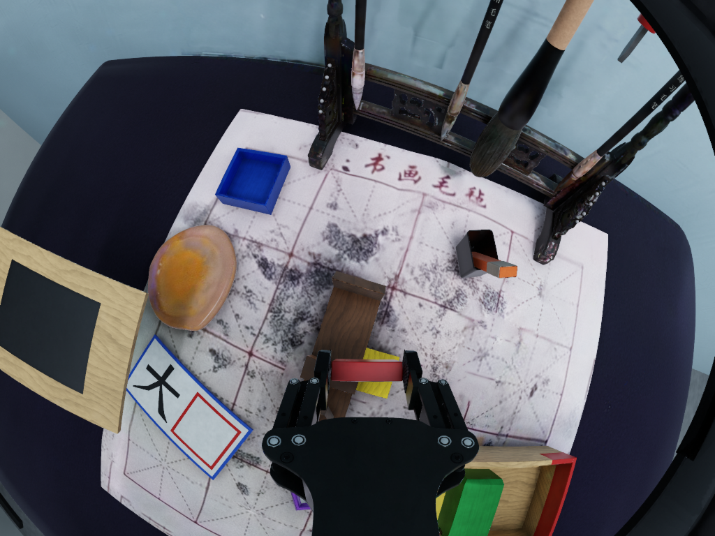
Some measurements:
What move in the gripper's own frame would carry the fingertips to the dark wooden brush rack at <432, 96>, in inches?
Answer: The dark wooden brush rack at <432, 96> is 2.2 inches to the right, 6.5 inches up and 4.4 inches forward.
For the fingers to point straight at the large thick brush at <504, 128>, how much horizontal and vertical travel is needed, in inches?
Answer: Move 3.9 inches to the right and 5.6 inches up to align with the large thick brush at <504, 128>.
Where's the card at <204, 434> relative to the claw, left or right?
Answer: Left.
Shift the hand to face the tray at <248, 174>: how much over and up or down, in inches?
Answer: About 4.7 inches to the left and 3.8 inches up.
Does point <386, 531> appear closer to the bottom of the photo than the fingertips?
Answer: Yes.
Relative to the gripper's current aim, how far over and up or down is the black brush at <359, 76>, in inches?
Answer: 0.2 inches to the left and 7.1 inches up to line up with the black brush at <359, 76>.
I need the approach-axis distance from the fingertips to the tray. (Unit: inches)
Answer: 6.8 inches more.
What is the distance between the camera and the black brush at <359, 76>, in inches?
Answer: I'd say 8.6 inches.
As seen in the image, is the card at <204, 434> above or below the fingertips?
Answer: The card at <204, 434> appears below the fingertips in the image.
